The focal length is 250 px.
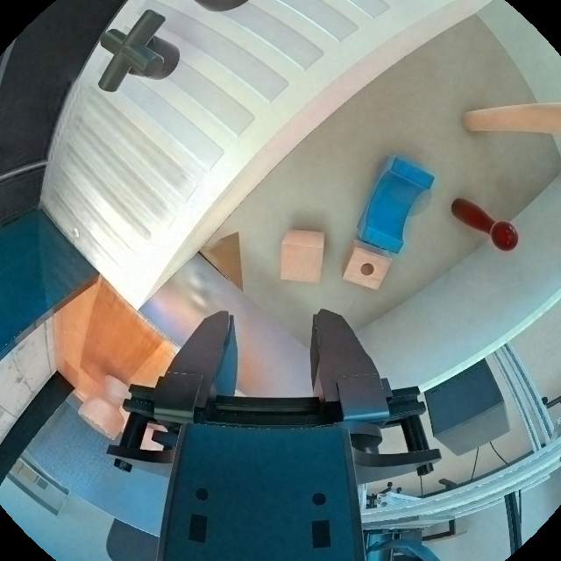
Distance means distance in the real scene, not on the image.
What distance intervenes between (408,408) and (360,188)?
0.493ft

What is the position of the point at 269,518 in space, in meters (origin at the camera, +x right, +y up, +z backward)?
(-0.001, -0.031, -0.022)

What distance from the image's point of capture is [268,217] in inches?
7.54

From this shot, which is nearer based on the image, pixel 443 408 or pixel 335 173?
pixel 335 173

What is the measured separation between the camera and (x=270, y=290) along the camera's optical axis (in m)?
0.226

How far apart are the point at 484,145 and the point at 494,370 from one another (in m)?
1.174

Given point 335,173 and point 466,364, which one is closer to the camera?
point 466,364

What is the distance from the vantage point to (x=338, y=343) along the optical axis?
8.1 centimetres

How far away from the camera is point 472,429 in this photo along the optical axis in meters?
0.330

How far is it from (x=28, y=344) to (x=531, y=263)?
44.5 centimetres

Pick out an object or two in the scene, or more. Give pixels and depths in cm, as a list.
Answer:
- blue block (387, 228): 15.7 cm
- wooden cylindrical stick (487, 117): 9.1 cm
- dark red pin (503, 242): 9.6 cm
- light wooden block (296, 251): 16.8 cm
- pale wooden block (381, 258): 17.2 cm

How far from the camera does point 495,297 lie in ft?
0.411

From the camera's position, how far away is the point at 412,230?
17.3cm

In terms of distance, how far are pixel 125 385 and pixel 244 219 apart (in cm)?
20.6

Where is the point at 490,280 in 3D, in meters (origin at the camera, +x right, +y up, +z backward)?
(0.156, 0.000, -0.138)

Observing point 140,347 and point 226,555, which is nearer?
point 226,555

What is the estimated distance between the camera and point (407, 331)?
17.9 cm

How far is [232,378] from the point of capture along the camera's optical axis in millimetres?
89
